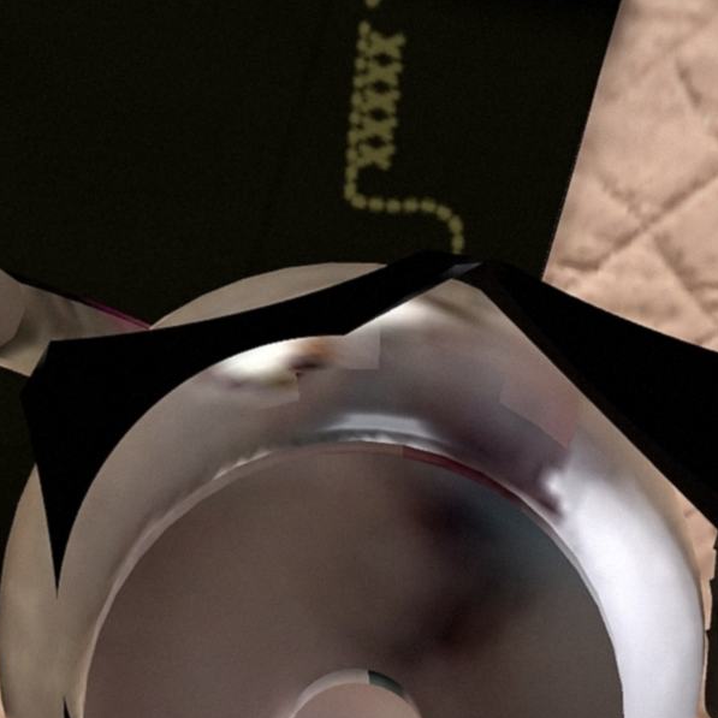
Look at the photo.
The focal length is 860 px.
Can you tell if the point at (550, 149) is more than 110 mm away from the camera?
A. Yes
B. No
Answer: A.
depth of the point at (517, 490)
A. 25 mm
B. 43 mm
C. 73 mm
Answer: C.
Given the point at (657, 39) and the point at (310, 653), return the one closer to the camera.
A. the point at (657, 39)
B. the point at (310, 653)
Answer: B.
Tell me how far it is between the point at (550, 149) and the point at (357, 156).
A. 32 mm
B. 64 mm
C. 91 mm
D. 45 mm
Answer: D.
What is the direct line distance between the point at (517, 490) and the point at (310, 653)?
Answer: 22 mm
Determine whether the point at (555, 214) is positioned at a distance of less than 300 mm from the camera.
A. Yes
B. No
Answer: A.
